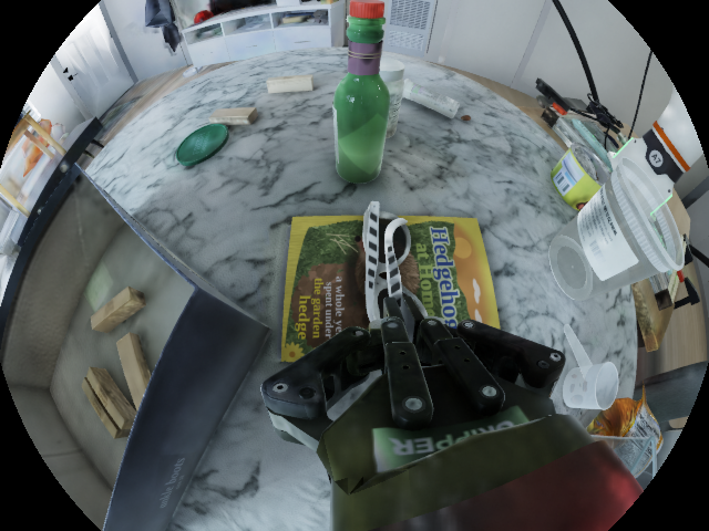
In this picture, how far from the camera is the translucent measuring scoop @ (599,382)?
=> ~15.3 centimeters
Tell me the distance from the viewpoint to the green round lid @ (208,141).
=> ~28.2 centimeters
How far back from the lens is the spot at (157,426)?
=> ~7.9 centimeters
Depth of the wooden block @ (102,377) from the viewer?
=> ~14.7 centimeters
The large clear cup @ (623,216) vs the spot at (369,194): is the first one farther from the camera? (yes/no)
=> No
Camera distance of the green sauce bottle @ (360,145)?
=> ~20.4 centimeters
